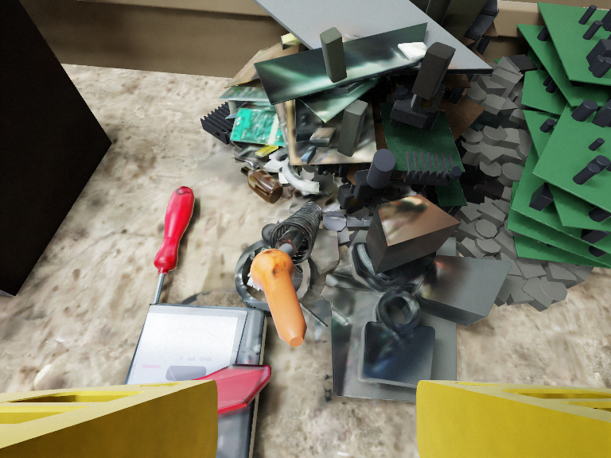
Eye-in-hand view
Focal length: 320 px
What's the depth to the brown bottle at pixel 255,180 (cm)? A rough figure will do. around 39 centimeters
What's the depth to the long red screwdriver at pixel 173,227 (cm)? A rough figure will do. around 36 centimeters
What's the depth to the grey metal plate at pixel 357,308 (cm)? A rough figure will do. around 33 centimeters
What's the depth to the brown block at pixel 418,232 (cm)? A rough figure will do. around 27 centimeters
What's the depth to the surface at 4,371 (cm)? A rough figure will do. around 30 centimeters
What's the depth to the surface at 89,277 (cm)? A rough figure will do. around 35 centimeters
